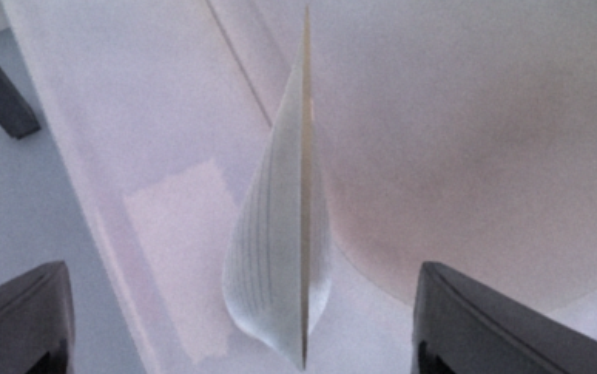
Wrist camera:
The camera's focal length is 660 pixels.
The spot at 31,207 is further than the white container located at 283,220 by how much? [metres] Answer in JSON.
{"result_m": 0.829}

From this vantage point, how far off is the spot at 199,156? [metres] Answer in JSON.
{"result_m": 0.224}

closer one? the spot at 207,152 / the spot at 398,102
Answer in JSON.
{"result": "spot at 207,152"}

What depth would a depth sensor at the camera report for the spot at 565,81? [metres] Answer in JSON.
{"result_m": 0.379}

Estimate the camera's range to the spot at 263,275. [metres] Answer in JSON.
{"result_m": 0.113}

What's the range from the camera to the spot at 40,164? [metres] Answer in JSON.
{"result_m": 0.950}

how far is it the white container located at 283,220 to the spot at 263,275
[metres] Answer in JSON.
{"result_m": 0.016}

